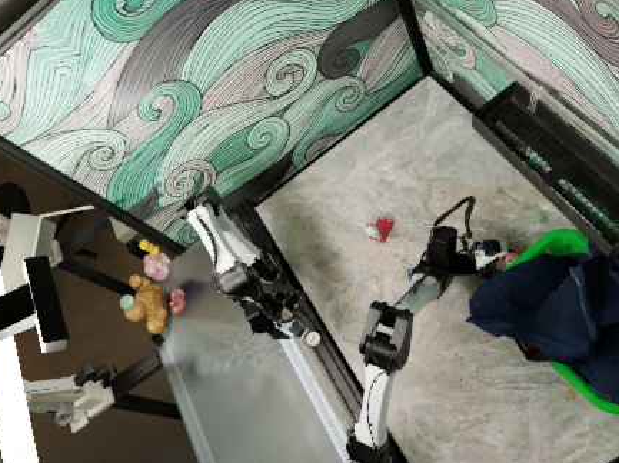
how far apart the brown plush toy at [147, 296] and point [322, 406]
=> 0.64 m
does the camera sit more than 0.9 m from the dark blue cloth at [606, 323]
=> yep
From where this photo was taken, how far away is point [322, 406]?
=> 1.53 m
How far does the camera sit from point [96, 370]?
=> 1.66 m
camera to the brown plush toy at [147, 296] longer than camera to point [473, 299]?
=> yep
